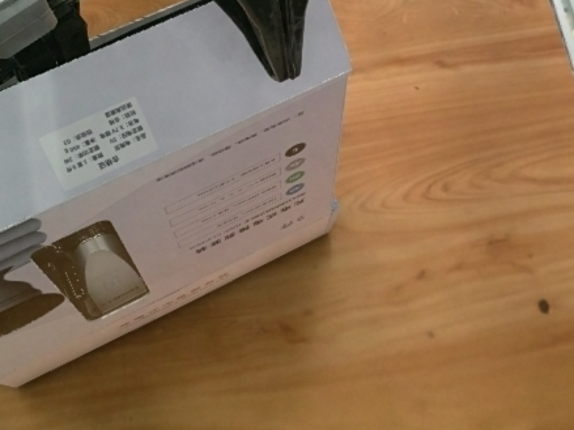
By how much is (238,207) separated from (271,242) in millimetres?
97

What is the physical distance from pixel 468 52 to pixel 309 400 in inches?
13.06

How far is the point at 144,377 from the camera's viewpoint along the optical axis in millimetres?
650

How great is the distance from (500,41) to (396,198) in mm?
179

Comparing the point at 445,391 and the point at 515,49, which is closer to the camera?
the point at 445,391

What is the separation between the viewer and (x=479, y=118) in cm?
72.1

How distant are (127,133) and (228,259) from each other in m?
0.210

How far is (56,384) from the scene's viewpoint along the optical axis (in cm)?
64.7

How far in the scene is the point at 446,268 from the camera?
26.87 inches

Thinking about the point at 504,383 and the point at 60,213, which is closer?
the point at 60,213

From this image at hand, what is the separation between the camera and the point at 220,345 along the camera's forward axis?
65.9 centimetres

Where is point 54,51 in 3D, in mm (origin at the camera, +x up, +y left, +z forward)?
(119, 170, 612)

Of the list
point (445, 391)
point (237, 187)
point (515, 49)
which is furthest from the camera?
point (515, 49)

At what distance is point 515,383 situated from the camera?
0.658m

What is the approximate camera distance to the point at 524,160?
0.712m

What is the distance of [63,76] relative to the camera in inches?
15.49

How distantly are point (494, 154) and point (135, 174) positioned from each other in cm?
38.7

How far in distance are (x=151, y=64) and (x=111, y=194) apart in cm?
6.9

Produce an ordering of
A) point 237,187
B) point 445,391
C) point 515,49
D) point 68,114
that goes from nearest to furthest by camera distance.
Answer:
point 68,114 → point 237,187 → point 445,391 → point 515,49

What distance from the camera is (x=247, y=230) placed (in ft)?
1.872

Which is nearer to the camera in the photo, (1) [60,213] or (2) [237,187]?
(1) [60,213]

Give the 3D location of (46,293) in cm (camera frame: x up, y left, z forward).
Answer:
(-4.6, 14.0, 49.7)

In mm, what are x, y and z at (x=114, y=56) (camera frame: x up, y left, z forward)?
(75, 82, 398)
